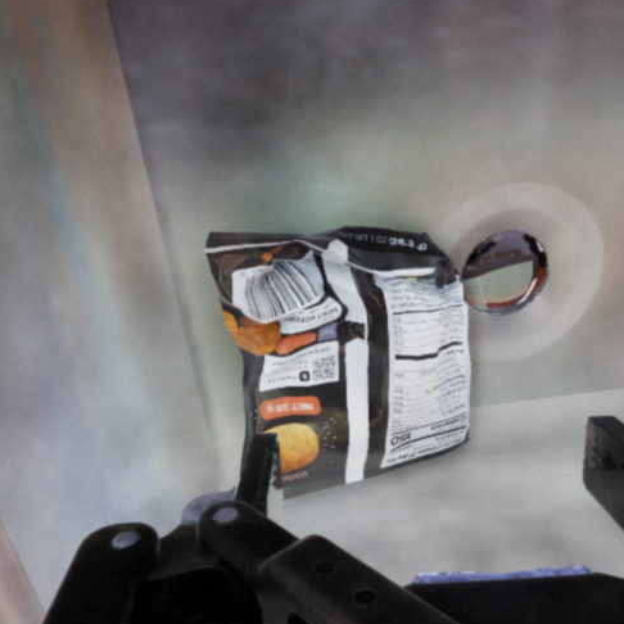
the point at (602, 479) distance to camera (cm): 14.4
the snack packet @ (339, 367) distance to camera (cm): 24.8
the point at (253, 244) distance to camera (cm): 20.9
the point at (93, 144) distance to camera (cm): 23.0
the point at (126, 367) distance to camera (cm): 26.4
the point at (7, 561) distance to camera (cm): 18.1
